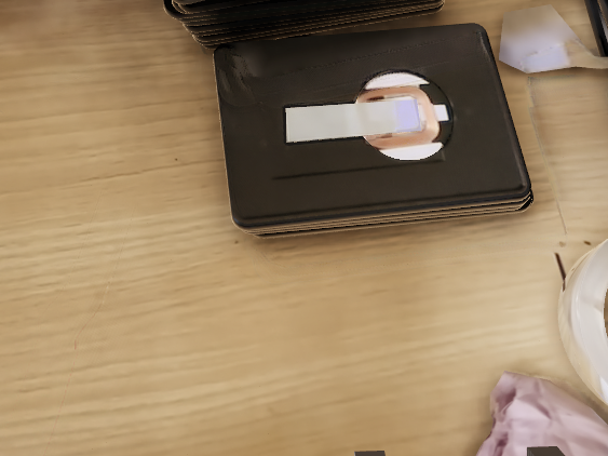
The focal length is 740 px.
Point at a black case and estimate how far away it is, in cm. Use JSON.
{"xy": [352, 107], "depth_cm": 38.2}
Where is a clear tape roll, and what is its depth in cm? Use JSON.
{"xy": [594, 371], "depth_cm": 34.2}
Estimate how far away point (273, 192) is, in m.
0.361
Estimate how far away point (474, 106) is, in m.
0.387
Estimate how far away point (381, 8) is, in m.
0.416
